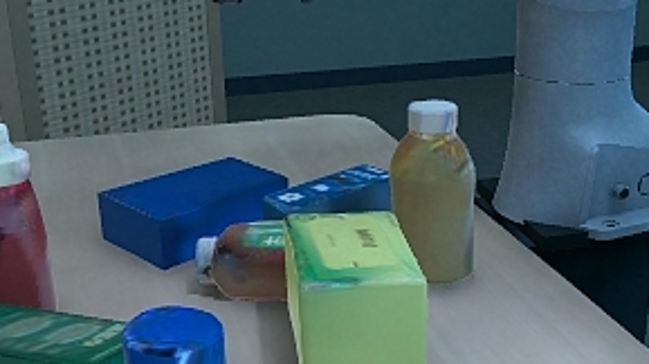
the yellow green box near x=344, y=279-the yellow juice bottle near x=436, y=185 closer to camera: The yellow green box
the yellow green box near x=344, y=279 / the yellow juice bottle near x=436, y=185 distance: 18 cm
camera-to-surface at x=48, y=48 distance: 160 cm
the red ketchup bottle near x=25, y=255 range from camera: 75 cm
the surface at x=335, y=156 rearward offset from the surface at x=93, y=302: 36 cm
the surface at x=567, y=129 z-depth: 91 cm
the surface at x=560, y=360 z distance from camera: 71 cm
